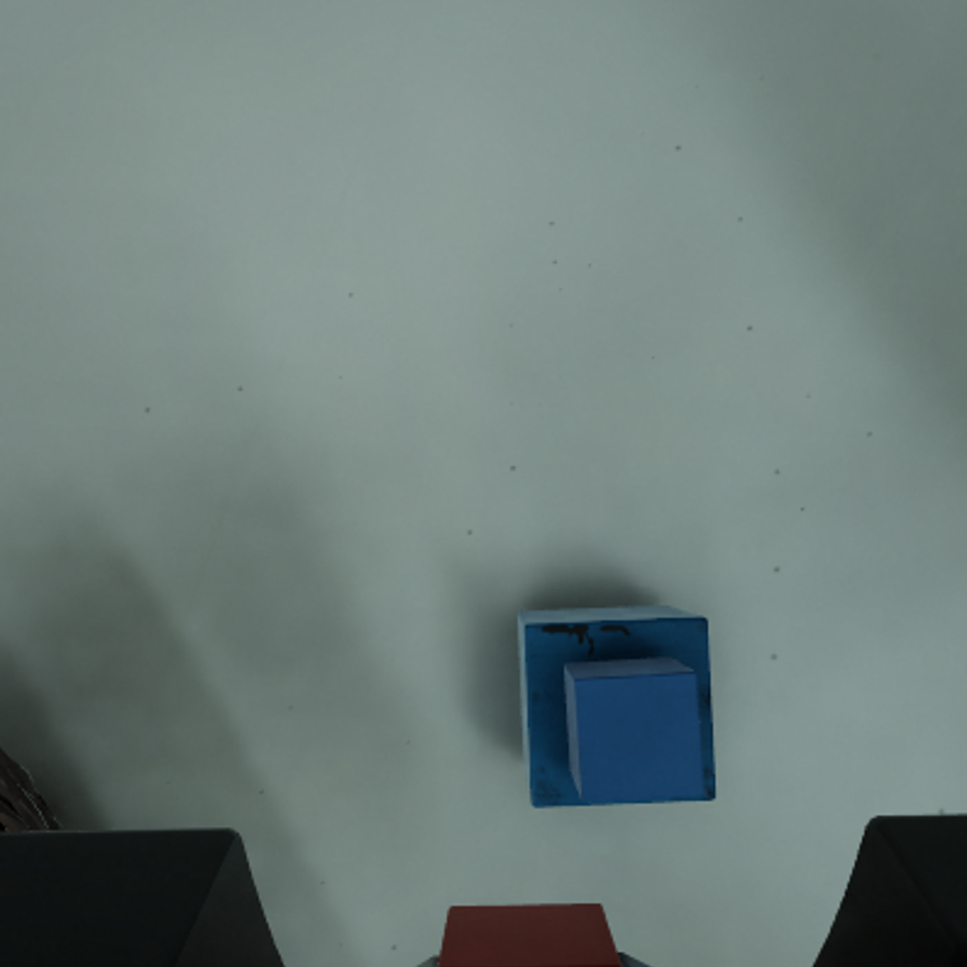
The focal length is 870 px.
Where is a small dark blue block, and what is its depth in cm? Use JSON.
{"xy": [643, 724], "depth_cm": 20.7}
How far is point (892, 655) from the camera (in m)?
0.29
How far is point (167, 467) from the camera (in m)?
0.29
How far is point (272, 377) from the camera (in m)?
0.29
